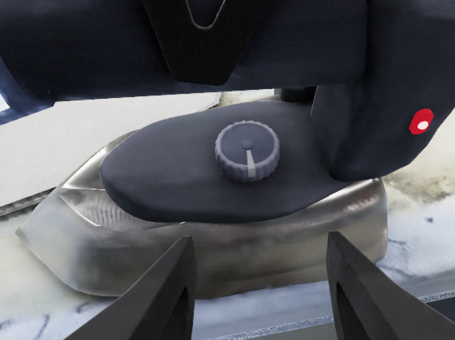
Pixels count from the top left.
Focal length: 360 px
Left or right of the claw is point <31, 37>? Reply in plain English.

Point <31, 37> is positioned to the gripper's left.

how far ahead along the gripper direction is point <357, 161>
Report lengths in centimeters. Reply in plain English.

Along where the gripper points, the separation between its tips and point <357, 161> is 3.7 centimeters.

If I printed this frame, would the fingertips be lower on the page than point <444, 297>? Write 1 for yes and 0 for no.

0.

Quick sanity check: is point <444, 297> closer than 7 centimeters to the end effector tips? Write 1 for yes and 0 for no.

0

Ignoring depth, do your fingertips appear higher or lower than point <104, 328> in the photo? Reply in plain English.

The fingertips are higher in the photo.

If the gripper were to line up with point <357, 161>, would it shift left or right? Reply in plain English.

Relative to my fingers, point <357, 161> is on my right.

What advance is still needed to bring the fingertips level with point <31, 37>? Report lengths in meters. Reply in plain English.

The along-axis distance from the fingertips to point <31, 37> works out to 0.015 meters.

